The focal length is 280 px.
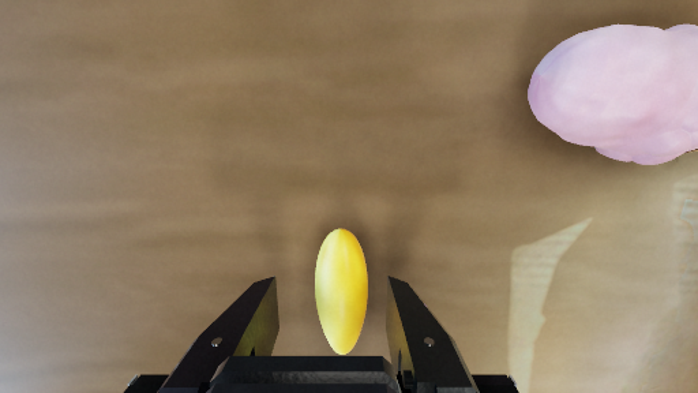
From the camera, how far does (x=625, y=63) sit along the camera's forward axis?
0.07 meters

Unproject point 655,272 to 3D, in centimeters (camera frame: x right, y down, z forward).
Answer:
(14.1, 3.5, 13.0)

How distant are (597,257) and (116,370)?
24.4 centimetres

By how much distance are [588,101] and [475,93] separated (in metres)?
0.04

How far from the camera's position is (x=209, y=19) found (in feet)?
0.34

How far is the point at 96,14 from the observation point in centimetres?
10.4

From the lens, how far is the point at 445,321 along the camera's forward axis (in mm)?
138

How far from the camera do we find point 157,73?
109 millimetres

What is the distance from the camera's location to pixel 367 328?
13.9 cm

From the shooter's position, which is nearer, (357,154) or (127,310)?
(357,154)

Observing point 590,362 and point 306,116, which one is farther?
point 590,362

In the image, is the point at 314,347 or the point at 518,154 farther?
the point at 314,347

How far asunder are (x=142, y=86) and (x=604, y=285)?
0.22m

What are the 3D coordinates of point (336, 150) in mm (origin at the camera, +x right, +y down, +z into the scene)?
(-5, -19, 116)

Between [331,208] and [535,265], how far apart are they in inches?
3.82

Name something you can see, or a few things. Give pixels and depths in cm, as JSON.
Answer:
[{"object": "yellow oval toy", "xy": [348, 295], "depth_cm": 10.8}, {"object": "pink ice cream cone", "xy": [593, 104], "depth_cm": 8.0}]

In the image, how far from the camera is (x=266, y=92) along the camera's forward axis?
111 mm

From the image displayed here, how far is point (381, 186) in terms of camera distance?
120 mm
